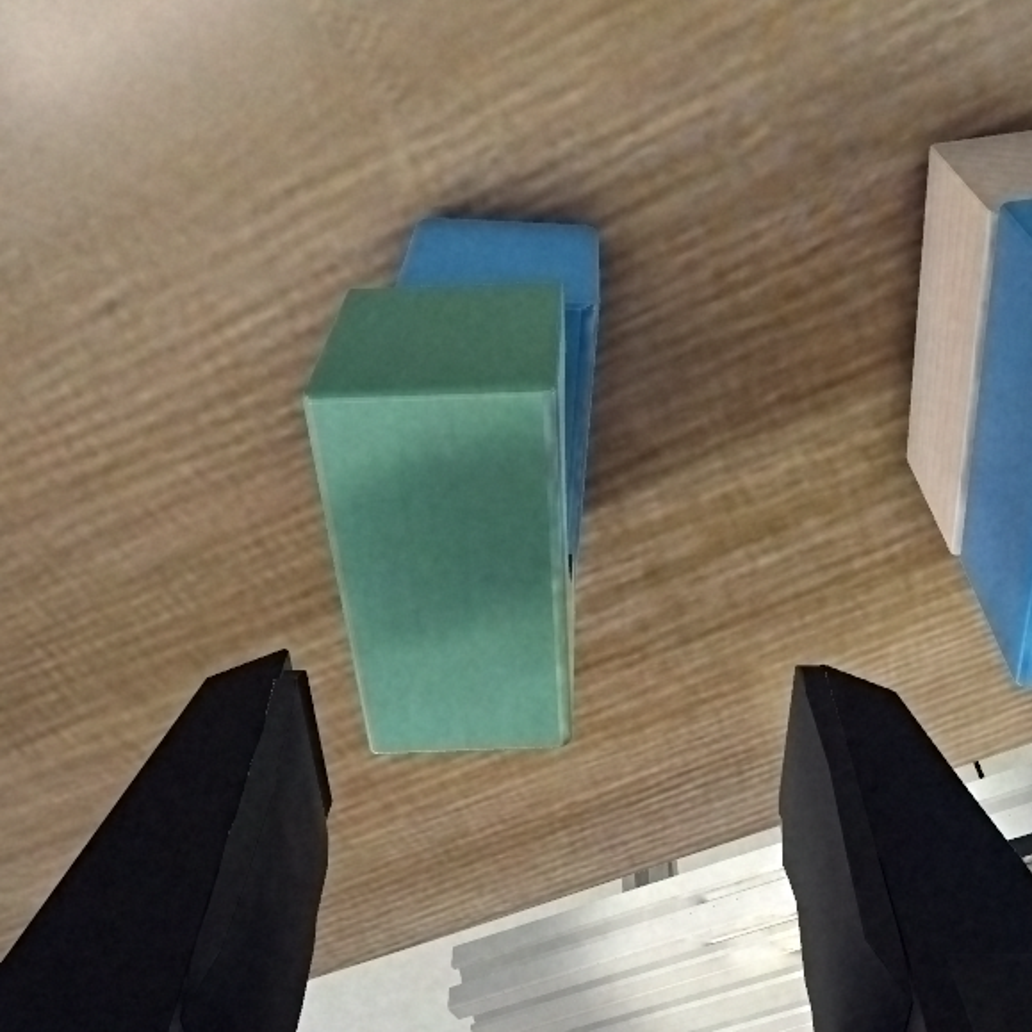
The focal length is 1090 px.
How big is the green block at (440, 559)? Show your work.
Real span ~ 6.7 cm
Edges: (431, 285), (447, 750)
Span in the image = sqrt((447 - 431)**2 + (750 - 285)**2) = 465 px
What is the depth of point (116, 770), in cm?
25.2
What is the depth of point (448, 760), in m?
0.251
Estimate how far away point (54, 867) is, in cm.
27.1
